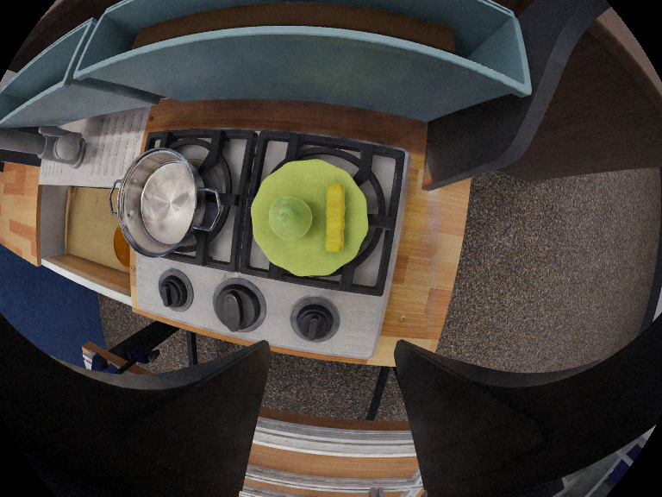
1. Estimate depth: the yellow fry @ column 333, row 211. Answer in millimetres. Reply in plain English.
The yellow fry @ column 333, row 211 has a depth from the camera of 194 millimetres.
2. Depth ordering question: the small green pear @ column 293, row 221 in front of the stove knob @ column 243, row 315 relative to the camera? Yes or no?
Yes.
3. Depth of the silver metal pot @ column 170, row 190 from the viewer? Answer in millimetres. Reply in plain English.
The depth at the silver metal pot @ column 170, row 190 is 209 millimetres.
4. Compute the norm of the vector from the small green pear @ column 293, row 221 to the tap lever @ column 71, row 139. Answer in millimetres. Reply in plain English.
The Euclidean distance from the small green pear @ column 293, row 221 to the tap lever @ column 71, row 139 measures 339 millimetres.
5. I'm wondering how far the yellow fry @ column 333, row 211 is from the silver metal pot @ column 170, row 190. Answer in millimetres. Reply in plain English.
The direct distance between the silver metal pot @ column 170, row 190 and the yellow fry @ column 333, row 211 works out to 161 millimetres.
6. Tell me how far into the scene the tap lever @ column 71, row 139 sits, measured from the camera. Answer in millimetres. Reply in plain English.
In camera coordinates, the tap lever @ column 71, row 139 has a depth of 186 millimetres.
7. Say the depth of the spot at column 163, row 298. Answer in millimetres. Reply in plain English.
From the lens, the spot at column 163, row 298 is about 222 millimetres away.
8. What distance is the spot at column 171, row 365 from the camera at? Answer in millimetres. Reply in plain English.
The camera sees the spot at column 171, row 365 at a depth of 851 millimetres.
